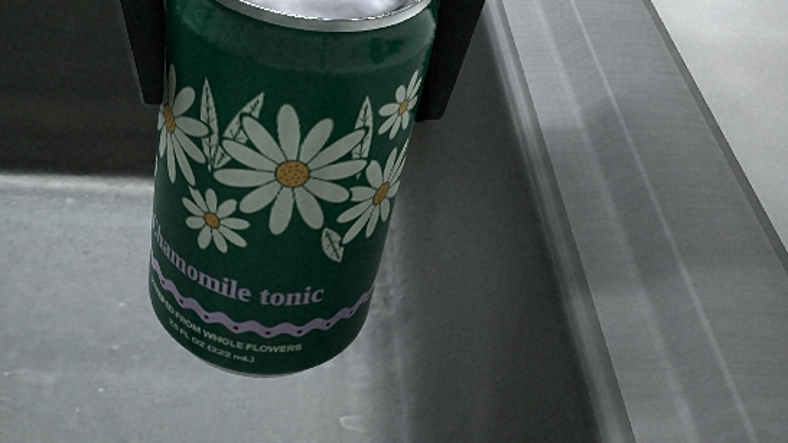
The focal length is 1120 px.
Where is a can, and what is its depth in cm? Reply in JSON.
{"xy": [349, 22], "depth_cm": 21.0}
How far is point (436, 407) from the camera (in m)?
0.367
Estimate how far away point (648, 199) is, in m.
0.281
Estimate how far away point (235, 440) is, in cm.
37.8
